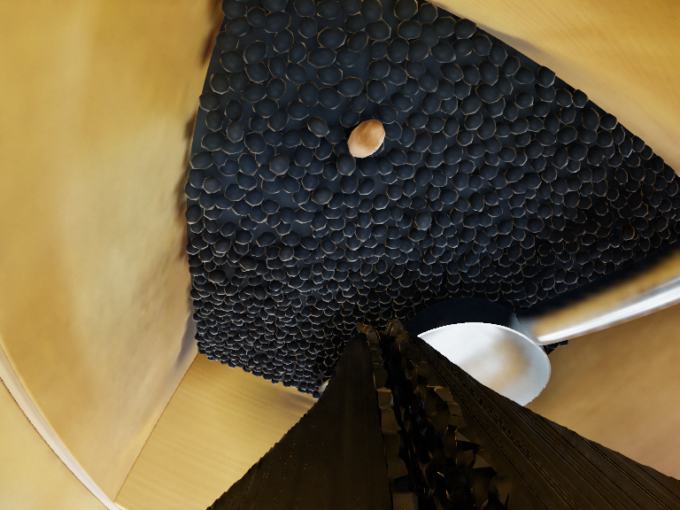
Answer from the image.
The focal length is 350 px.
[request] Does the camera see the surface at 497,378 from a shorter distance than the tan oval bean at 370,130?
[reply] nope
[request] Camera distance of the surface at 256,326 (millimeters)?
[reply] 232mm
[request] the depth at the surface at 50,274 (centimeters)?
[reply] 6.9cm
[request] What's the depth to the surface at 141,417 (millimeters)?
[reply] 179mm
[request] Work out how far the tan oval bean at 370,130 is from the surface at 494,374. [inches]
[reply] 6.9in
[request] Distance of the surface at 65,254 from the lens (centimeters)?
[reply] 7.3cm
